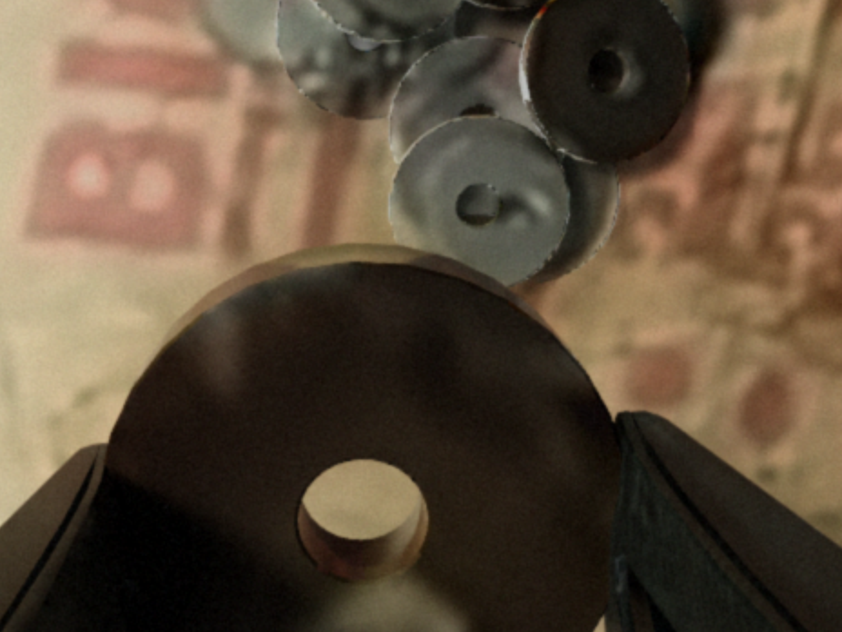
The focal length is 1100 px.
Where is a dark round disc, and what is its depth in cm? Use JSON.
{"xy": [332, 342], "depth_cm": 9.0}
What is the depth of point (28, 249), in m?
0.177
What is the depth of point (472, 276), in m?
0.092
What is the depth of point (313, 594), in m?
0.094
